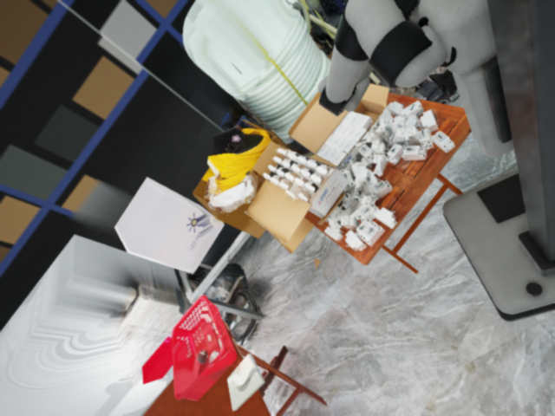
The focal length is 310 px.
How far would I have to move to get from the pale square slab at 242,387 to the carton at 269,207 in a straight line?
651 millimetres
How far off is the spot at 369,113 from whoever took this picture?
1296 millimetres
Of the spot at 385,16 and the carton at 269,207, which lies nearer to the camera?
The spot at 385,16
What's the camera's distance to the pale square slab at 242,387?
1105 millimetres
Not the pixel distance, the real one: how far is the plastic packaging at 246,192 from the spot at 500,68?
844 millimetres
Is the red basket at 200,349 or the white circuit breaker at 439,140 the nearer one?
The white circuit breaker
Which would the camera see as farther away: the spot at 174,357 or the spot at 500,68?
The spot at 174,357
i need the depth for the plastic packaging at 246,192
1168 millimetres
